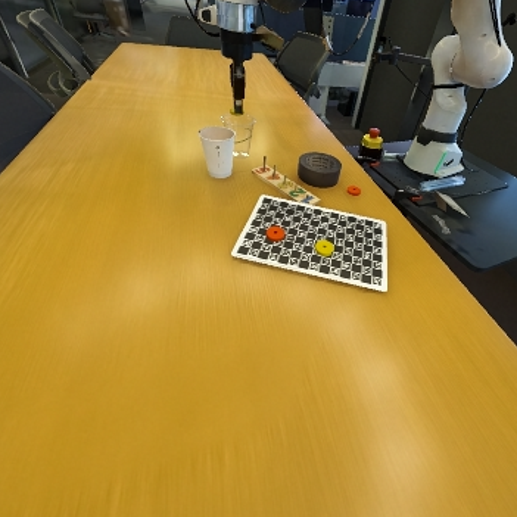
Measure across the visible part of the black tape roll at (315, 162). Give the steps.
Real size ≈ 11.7 cm
Edge pixels: (297, 165), (340, 174)
Apparent size = √((340 − 297)² + (174 − 165)²) = 44 px
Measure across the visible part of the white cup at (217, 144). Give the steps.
Real size ≈ 13.2 cm
Edge pixels: (217, 126), (217, 178)
Apparent size = 178 − 126 = 52 px
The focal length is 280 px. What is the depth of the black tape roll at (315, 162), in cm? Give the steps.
Distance = focal length × real size / apparent size = 280 × 11.7 / 44 = 74.5 cm
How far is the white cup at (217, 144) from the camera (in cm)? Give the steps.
Distance = focal length × real size / apparent size = 280 × 13.2 / 52 = 71.1 cm
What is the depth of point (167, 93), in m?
1.180
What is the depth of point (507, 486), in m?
0.324
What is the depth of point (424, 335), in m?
0.461
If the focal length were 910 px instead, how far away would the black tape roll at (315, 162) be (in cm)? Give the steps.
Distance = focal length × real size / apparent size = 910 × 11.7 / 44 = 242.0 cm
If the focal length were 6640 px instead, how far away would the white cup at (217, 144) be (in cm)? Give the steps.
Distance = focal length × real size / apparent size = 6640 × 13.2 / 52 = 1685.5 cm
